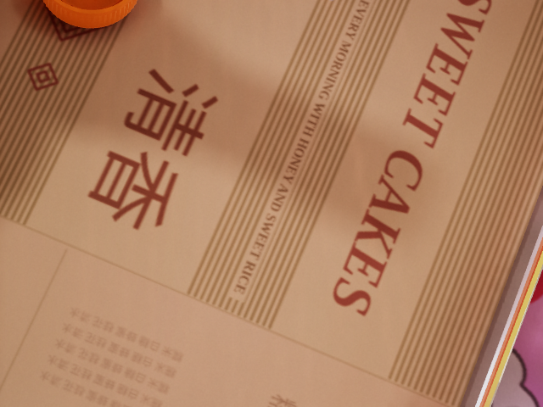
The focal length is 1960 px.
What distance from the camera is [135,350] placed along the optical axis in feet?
1.779

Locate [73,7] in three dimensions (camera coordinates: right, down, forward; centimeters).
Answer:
(-5.7, -5.7, 56.5)

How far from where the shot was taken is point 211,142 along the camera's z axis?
0.568 m

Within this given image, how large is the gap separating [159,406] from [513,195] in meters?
0.122

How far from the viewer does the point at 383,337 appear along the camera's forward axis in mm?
552

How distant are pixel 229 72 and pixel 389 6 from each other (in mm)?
55

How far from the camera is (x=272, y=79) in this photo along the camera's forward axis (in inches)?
22.75

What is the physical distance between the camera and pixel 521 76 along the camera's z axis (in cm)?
58.8

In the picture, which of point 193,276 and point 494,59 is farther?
point 494,59

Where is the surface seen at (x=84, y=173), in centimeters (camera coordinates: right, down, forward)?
(-5.3, -0.9, 55.9)

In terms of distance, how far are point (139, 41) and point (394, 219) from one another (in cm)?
9.1

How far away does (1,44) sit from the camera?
0.571m

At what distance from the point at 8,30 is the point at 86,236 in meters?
0.068

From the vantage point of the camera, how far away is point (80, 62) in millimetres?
572

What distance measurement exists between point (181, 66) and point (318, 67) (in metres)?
0.041

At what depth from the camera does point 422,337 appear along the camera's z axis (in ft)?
1.817

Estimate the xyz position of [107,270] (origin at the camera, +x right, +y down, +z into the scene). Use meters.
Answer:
(-0.046, 0.019, 0.550)

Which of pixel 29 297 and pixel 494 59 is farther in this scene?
pixel 494 59

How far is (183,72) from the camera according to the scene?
0.575 metres

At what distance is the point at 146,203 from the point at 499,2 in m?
0.127

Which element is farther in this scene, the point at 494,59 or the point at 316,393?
the point at 494,59
